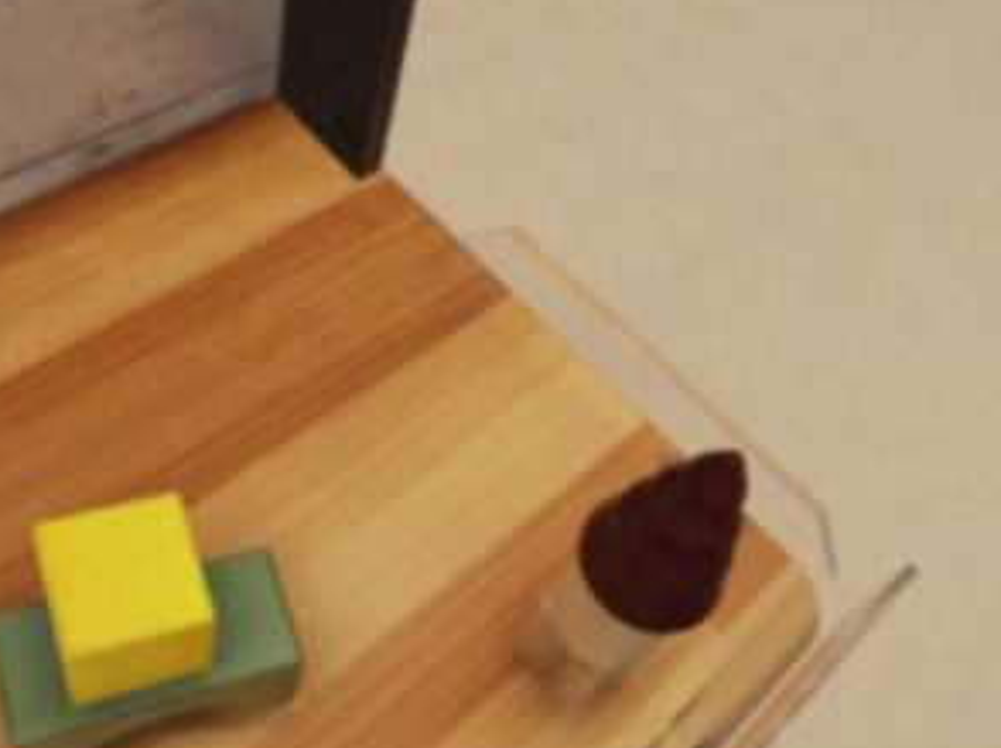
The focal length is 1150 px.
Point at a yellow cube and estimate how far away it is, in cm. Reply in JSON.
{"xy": [138, 575], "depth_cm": 22.6}
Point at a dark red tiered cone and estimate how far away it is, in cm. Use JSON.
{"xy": [630, 555], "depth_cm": 23.6}
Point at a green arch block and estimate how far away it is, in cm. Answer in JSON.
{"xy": [22, 664], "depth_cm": 23.9}
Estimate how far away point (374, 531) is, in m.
0.310
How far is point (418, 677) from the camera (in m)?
0.292
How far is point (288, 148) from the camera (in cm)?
37.3
